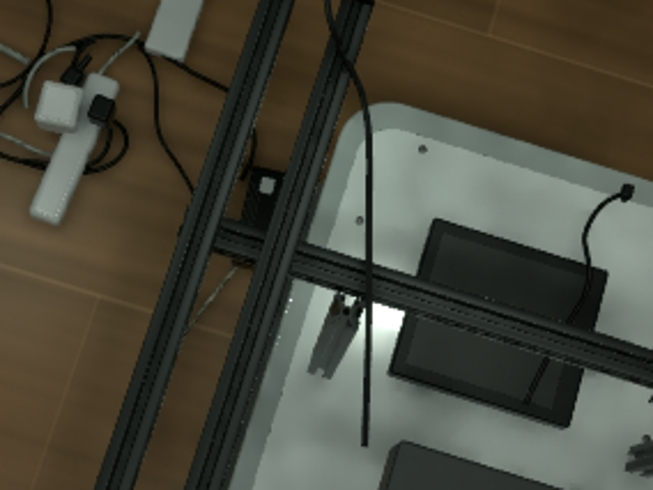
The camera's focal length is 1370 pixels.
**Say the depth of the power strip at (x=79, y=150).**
213 cm

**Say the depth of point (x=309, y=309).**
162 cm

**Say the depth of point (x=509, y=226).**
166 cm

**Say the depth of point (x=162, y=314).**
119 cm

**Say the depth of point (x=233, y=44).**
221 cm

